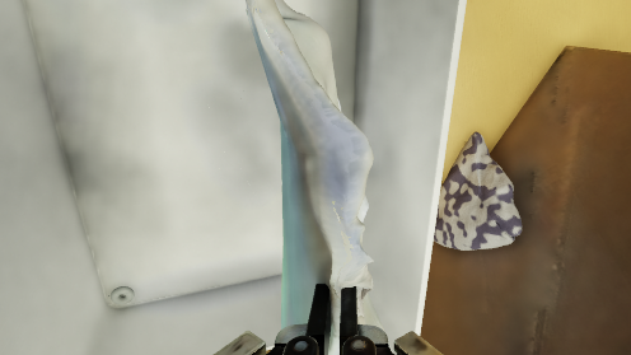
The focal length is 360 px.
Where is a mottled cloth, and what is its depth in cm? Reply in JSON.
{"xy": [476, 202], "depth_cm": 43.6}
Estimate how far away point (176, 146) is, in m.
0.341
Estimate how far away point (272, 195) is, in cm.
39.4
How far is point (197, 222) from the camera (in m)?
0.374
